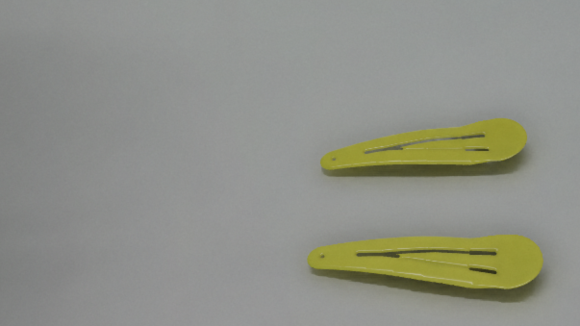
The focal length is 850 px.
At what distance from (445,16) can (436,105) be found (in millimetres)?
36

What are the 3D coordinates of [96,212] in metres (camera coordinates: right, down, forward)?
(-0.039, 0.010, 0.183)

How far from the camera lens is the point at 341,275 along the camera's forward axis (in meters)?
0.165

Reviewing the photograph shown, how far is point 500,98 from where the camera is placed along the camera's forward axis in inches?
7.78

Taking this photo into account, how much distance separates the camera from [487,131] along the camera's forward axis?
18.4 cm

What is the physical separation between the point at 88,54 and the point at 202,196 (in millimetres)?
60

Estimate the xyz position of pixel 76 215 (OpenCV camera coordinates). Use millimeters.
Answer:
(-43, 11, 182)

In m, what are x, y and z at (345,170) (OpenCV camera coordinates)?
(0.012, 0.002, 0.185)

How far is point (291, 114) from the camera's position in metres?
0.199

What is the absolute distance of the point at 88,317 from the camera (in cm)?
16.4

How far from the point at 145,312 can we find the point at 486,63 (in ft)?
0.331

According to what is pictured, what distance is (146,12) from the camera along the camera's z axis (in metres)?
0.232

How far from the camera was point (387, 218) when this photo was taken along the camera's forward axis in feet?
0.572

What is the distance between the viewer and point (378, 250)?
0.163m

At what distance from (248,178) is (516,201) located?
0.057 metres

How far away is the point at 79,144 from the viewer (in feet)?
0.648
